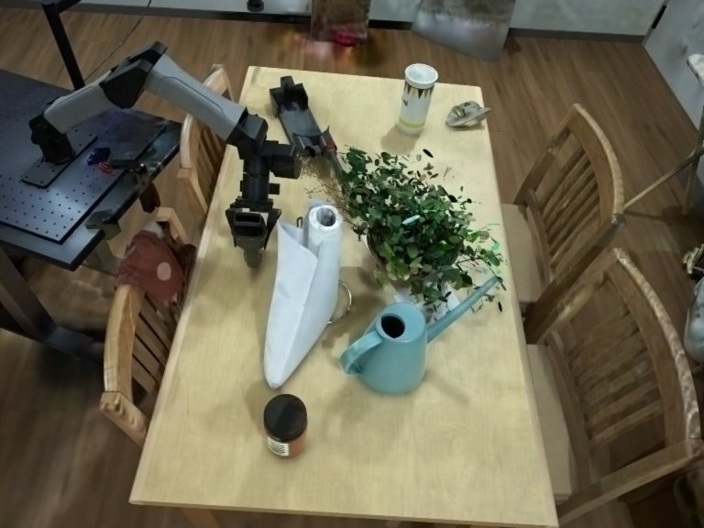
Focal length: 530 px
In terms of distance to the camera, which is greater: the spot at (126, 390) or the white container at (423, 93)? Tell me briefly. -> The white container at (423, 93) is farther.
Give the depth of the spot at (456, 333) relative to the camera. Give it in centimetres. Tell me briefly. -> 115.6cm or so.
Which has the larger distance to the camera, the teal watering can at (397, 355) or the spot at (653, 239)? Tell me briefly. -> the spot at (653, 239)
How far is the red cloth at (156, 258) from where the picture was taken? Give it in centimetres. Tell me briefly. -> I'd say 106.6cm.
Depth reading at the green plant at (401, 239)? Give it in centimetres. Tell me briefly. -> Close to 105.6cm.
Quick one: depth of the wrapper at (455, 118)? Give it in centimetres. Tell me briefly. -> About 157.7cm.
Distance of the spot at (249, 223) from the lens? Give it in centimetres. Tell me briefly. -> Its depth is about 107.4cm.
